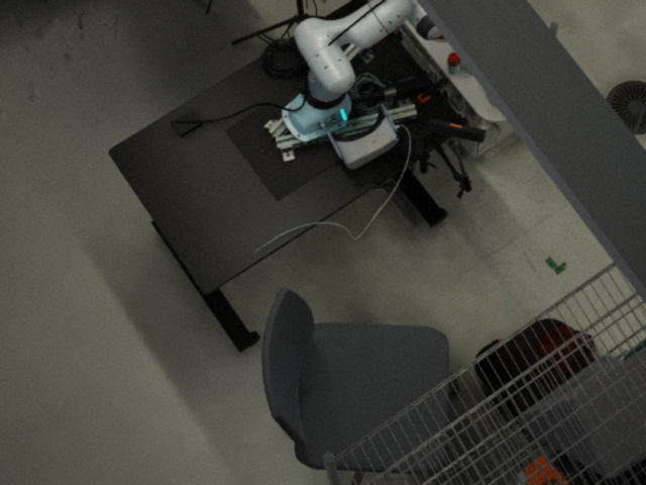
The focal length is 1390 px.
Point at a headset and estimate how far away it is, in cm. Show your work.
Position in the image: (378, 142)
Edge pixels: (336, 152), (393, 124)
Size in the image = √((393 − 336)² + (152 − 124)²) = 64 px
Actual size ≈ 19.9 cm
Depth = focal length × actual size ÷ size in the image = 1390 × 19.9 ÷ 64 = 432.2 cm
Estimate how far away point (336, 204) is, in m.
4.39
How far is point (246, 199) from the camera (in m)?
4.41
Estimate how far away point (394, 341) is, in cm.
451.1
